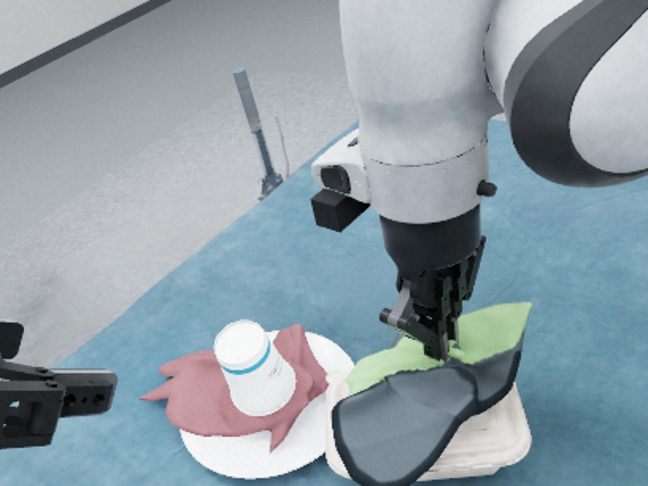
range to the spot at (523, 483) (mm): 546
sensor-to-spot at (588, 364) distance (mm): 640
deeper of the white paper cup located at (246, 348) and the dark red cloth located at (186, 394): dark red cloth
